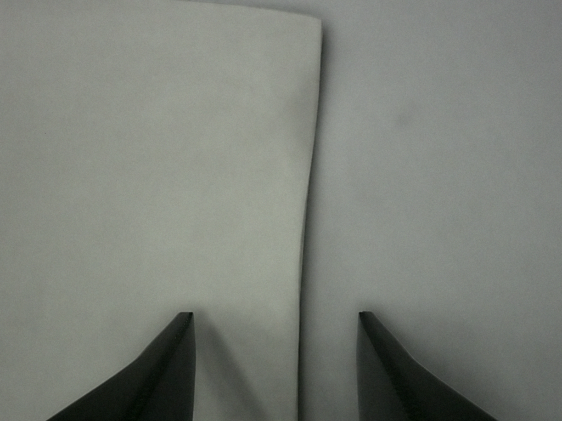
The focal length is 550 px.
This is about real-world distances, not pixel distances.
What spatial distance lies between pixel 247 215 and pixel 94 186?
38 mm

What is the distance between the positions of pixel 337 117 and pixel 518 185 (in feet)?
0.16

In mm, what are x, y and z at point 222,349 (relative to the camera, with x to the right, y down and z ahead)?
(-15, 35, 137)

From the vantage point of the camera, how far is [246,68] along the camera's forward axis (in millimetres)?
123

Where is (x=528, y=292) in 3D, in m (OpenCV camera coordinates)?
(0.062, 0.021, 0.139)

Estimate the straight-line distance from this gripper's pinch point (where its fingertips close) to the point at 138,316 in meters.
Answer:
0.04

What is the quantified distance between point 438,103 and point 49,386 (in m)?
0.12

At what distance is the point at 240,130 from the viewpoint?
12.8 cm

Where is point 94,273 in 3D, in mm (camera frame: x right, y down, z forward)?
(-46, 16, 137)

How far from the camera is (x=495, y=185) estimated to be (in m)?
0.14

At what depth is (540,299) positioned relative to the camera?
5.50 inches

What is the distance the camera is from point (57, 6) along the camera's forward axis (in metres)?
0.12

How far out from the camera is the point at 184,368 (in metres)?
0.12

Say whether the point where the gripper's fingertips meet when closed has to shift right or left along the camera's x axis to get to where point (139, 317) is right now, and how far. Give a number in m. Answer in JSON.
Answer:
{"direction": "left", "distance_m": 0.034}

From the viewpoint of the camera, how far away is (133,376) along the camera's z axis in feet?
0.32

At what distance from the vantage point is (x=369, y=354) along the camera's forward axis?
4.42 inches

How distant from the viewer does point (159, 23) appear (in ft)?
0.40

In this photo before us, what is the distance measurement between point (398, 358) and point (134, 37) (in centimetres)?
8.9

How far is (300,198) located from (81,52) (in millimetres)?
60

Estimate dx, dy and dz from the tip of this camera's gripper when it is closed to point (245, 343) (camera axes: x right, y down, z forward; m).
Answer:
(-0.008, -0.006, 0.003)
